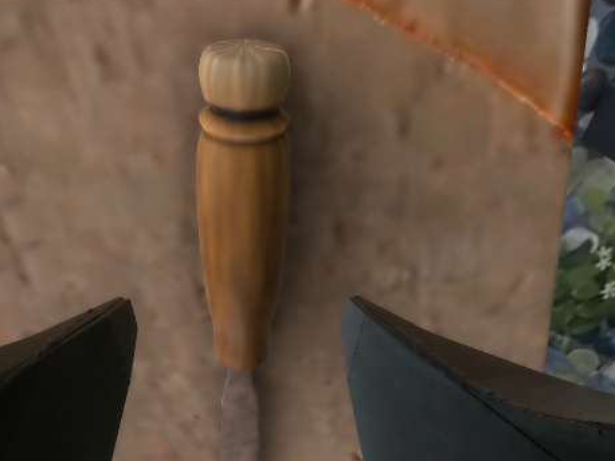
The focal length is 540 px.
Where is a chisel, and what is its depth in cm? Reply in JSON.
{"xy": [255, 124], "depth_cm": 10.9}
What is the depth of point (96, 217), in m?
0.141
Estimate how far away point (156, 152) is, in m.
0.132
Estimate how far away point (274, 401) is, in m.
0.176
